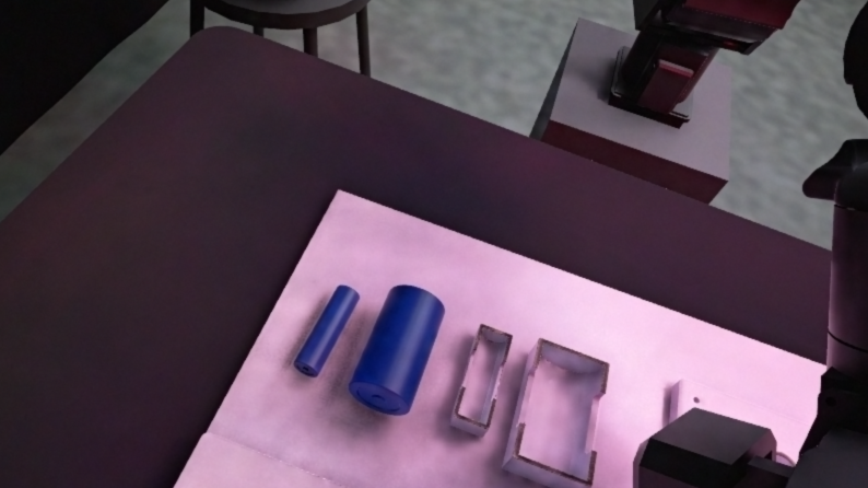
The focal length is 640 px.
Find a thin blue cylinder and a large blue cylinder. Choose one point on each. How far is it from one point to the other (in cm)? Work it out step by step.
Thin blue cylinder: at (314, 358), depth ~ 32.6 cm
Large blue cylinder: at (396, 324), depth ~ 32.4 cm
Difference across the image ~ 4.5 cm
Depth difference = 32.6 - 32.4 = 0.2 cm
Straight-line distance = sqrt(difference across the image**2 + depth difference**2) = sqrt(4.5**2 + 0.2**2) = 4.5 cm
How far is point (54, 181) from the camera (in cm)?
39.0
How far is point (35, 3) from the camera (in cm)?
121.3
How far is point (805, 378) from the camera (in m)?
0.379
